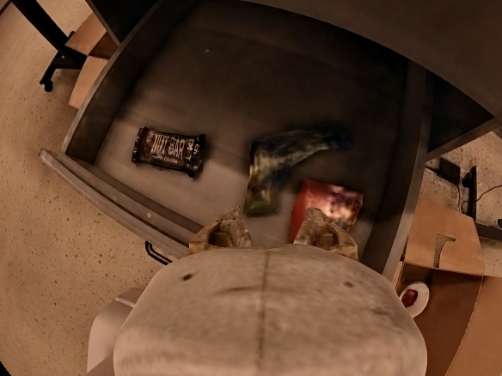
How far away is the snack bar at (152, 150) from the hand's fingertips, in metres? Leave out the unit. 0.247
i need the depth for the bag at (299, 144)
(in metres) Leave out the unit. 0.323
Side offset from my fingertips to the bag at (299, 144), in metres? right by 0.036
